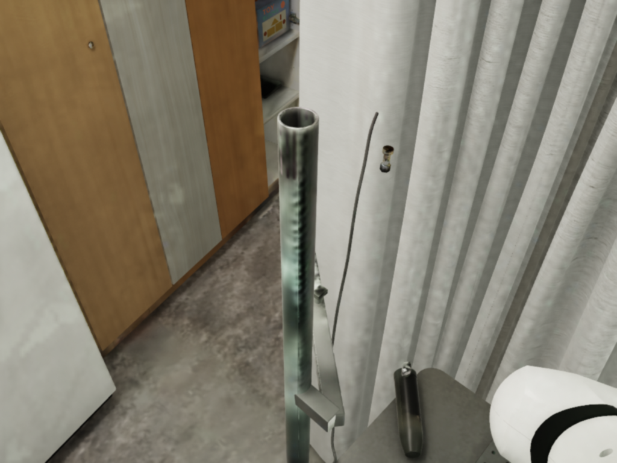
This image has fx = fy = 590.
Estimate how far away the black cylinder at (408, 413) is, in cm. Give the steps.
Actual span ≈ 15.3 cm
Edge pixels: (403, 363), (413, 458)
Apparent span = √((413 - 403)² + (458 - 363)²) = 96 px
Depth = focal length · actual span / apparent span = 590 · 15.3 / 96 = 94.0 cm
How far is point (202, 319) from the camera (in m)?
2.330
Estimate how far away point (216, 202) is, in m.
2.340
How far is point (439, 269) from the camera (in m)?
1.179
